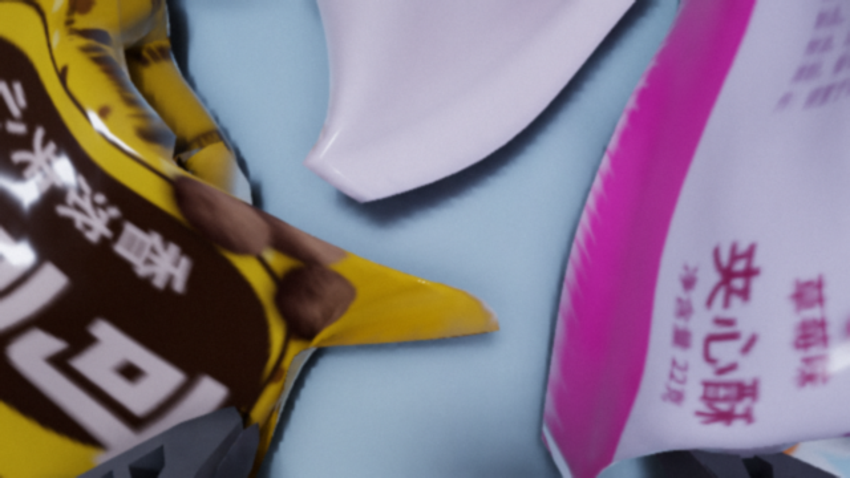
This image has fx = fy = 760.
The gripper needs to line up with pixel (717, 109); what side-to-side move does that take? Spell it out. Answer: Forty-two millimetres right.
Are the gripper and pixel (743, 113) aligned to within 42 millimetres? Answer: No.
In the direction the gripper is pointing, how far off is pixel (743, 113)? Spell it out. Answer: Five millimetres.
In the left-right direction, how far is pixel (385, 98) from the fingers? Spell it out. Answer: Ten millimetres left.
